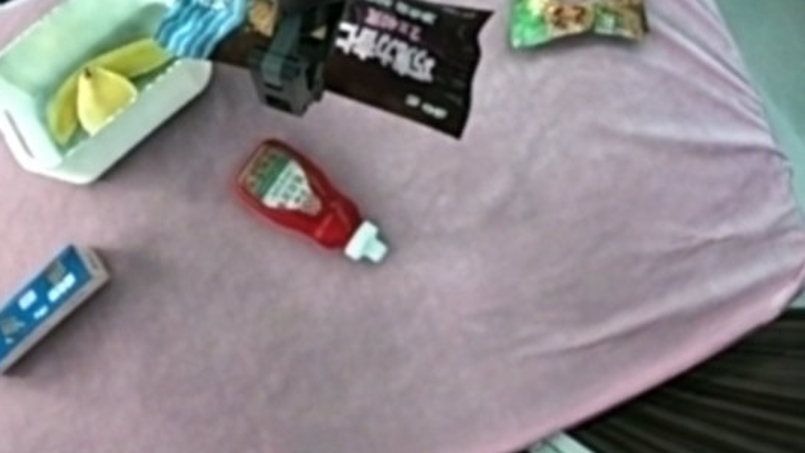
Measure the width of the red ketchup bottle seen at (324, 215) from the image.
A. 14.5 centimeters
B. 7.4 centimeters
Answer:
B
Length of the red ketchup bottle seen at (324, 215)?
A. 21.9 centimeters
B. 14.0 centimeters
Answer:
B
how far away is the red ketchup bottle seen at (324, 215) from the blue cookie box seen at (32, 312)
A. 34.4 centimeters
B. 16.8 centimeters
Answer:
A
